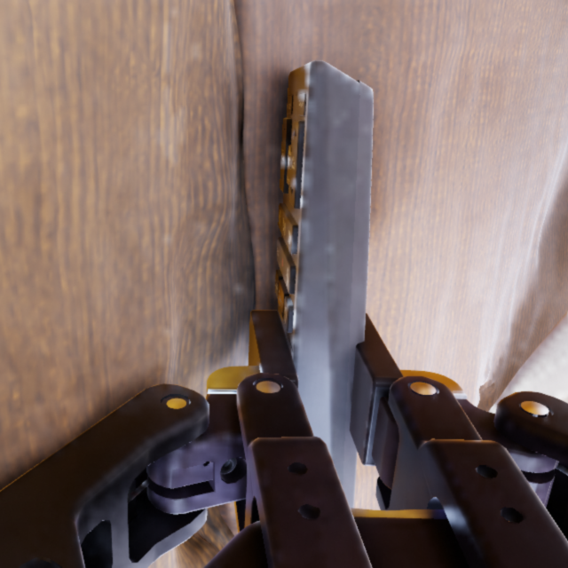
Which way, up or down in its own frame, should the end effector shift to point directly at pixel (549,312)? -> Down.
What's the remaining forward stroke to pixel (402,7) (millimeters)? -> ~37 mm.
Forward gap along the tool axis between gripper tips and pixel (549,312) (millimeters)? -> ~170 mm.
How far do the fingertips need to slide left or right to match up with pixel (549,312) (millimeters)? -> Right 160 mm.
